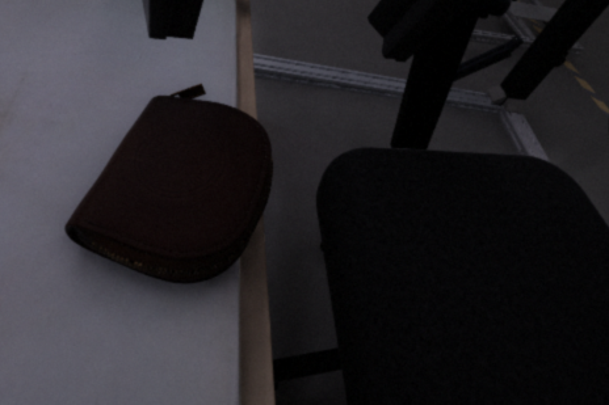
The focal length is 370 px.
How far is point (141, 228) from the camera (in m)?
0.174
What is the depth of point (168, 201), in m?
0.185
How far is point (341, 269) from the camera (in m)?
0.444
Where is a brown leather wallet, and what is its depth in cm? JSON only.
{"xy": [198, 190], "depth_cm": 19.3}
